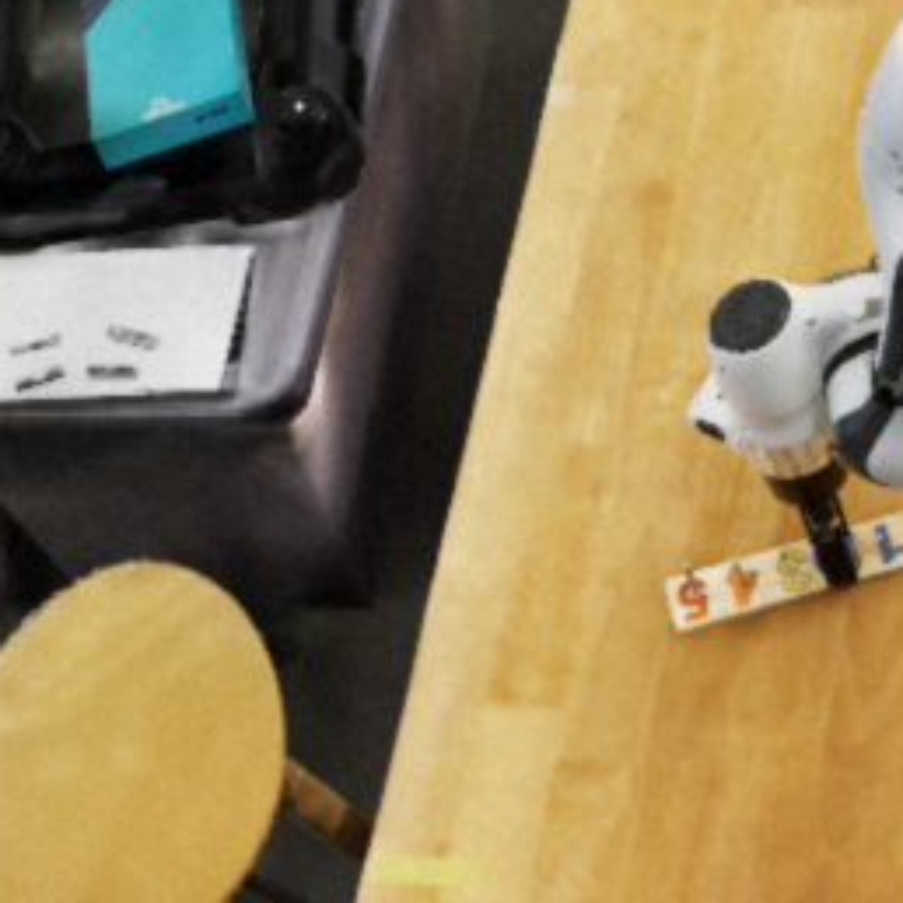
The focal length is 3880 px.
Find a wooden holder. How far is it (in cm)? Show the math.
Position in the image: (778, 575)
Edge pixels: (669, 605), (815, 563)
Size in pixels = √((815 - 669)² + (605 - 563)²) = 152 px
Real size ≈ 13.1 cm
Distance = focal length × real size / size in pixels = 3880 × 13.1 / 152 = 334.4 cm
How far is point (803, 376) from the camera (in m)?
3.07
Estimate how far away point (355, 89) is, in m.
4.12
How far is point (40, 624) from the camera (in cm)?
345.4
